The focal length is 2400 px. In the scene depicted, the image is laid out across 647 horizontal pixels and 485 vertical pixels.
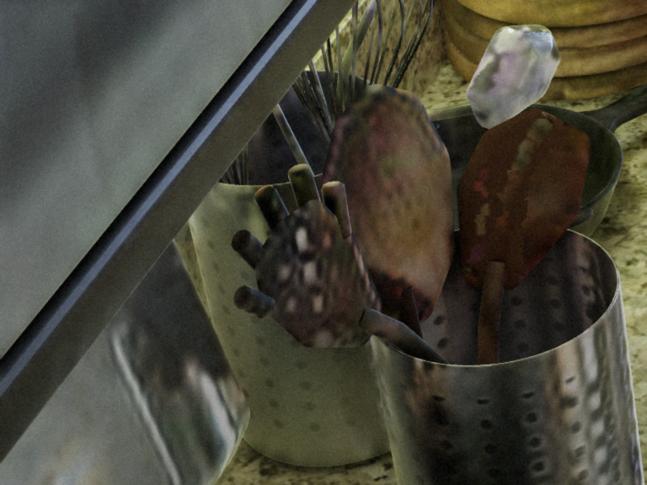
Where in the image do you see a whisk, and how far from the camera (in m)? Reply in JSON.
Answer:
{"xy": [409, 56], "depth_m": 1.221}

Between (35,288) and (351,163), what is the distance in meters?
0.601

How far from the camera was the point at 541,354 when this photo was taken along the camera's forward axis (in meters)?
1.027

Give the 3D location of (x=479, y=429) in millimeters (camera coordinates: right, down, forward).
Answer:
(68, 82, 1046)

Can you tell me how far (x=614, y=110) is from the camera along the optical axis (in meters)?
1.488

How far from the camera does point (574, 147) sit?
110.0 cm

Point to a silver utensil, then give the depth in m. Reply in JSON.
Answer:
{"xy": [521, 52], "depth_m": 1.164}

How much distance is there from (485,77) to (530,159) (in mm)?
76

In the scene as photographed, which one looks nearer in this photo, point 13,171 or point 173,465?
point 13,171

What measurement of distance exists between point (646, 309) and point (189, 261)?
0.261m

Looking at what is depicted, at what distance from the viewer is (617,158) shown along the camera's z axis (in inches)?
56.52

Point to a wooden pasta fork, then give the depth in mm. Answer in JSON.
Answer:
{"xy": [294, 288], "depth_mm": 998}

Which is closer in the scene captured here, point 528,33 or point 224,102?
point 224,102

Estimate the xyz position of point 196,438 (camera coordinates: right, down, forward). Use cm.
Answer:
(-5.5, 8.5, 104.6)

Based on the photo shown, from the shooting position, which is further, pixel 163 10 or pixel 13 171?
pixel 163 10

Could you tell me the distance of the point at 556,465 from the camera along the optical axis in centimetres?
105.8

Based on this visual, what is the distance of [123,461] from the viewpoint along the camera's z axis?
3.275 feet

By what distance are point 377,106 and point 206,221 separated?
181mm

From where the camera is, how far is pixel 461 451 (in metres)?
1.056

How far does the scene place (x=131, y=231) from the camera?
50.4cm

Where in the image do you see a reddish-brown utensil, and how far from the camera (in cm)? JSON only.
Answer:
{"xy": [547, 164], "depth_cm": 110.4}
